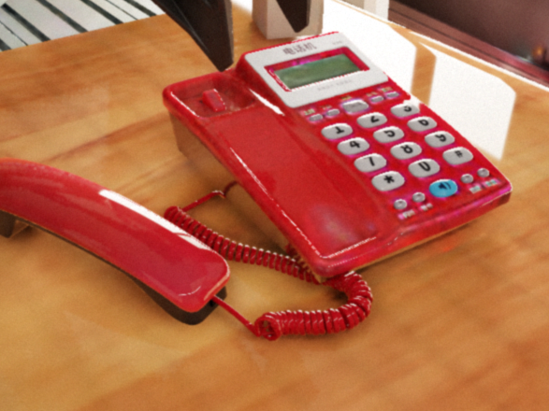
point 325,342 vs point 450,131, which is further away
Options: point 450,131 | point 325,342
point 450,131

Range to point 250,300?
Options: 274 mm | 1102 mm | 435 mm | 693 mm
435 mm

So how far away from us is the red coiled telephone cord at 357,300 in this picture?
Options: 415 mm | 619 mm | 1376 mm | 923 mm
415 mm

